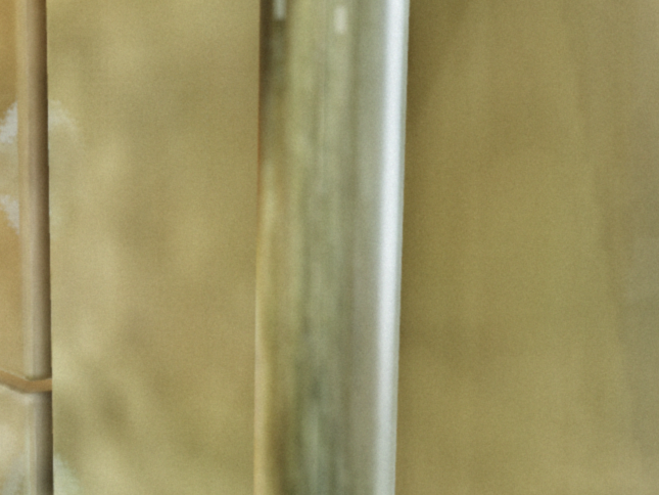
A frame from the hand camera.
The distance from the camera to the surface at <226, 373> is 149 millimeters.
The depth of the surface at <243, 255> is 144 millimeters.
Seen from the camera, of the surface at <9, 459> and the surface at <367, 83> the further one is the surface at <9, 459>.
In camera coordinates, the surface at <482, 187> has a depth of 112 millimeters.
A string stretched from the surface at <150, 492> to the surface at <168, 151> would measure 51 millimeters.
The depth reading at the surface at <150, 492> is 166 millimeters.
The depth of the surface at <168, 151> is 157 millimeters.
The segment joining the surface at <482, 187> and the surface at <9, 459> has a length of 130 millimeters.
